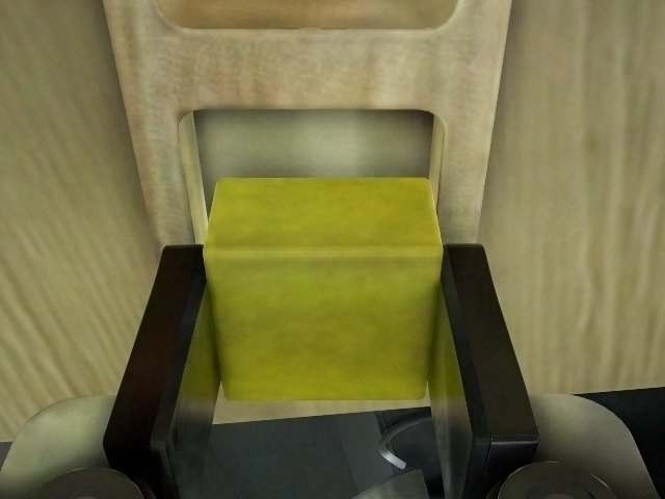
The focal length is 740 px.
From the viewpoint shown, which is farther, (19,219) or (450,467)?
(19,219)

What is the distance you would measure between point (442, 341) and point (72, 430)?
1.85 inches

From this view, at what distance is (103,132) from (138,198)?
0.014m

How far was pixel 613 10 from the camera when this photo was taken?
0.366ft

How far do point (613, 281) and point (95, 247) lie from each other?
0.102 metres

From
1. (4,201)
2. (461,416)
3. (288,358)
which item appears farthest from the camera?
(4,201)

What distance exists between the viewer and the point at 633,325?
0.155 meters

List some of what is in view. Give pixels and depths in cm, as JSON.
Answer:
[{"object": "yellow wooden block", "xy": [323, 329], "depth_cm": 10.4}]

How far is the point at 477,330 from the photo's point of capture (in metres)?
0.091

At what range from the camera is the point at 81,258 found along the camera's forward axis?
0.144m

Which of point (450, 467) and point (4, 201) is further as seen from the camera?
point (4, 201)

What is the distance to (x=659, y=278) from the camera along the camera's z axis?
0.479 feet

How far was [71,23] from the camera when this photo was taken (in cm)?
11.4

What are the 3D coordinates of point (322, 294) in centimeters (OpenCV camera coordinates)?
(-0.1, 0.6, 10.0)

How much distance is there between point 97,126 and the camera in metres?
0.125

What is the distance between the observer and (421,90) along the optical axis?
105 mm

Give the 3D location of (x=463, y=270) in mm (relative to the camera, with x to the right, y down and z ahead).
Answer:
(18, 3, 100)

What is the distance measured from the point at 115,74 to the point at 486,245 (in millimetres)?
73
